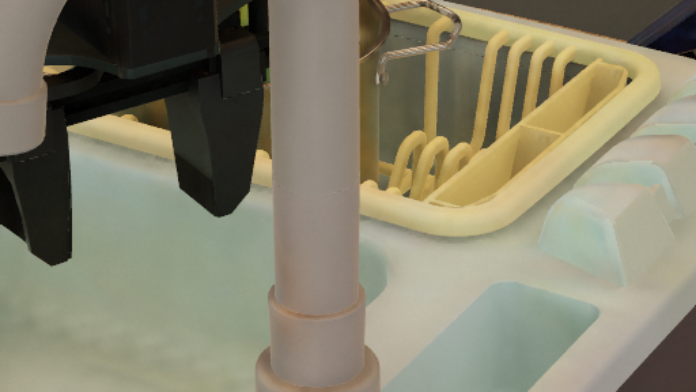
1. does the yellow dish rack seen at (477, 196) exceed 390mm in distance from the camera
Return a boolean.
True
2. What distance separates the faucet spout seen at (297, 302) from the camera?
525mm.
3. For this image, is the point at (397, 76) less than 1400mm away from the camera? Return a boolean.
True
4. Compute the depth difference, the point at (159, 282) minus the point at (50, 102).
120mm.
